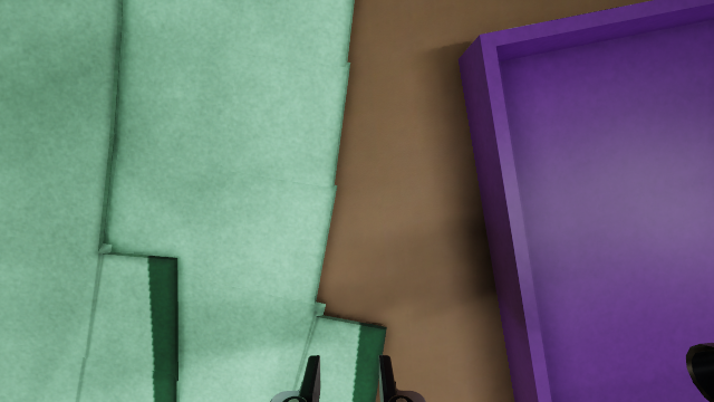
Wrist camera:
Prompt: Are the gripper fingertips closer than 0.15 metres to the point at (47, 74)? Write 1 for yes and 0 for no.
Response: 0

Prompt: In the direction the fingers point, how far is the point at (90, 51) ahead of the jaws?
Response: about 0.042 metres

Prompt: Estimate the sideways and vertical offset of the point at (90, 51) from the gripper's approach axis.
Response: left by 0.166 metres; up by 0.187 metres

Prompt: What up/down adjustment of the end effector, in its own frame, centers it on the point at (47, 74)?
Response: up by 0.173 metres

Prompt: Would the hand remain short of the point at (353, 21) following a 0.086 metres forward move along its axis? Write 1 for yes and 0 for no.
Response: 0

